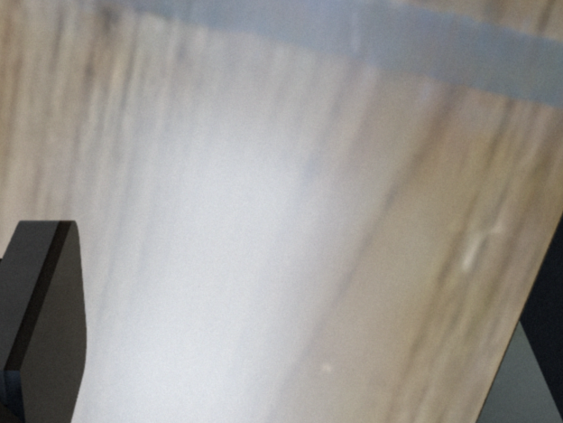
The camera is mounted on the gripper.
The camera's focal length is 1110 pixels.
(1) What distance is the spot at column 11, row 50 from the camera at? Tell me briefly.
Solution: In this image, the depth of the spot at column 11, row 50 is roughly 31.1 cm.
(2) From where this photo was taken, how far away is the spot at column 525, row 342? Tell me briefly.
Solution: The range from the camera to the spot at column 525, row 342 is 137.4 cm.
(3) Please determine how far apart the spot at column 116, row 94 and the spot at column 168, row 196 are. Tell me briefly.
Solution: The spot at column 116, row 94 and the spot at column 168, row 196 are 3.5 cm apart.
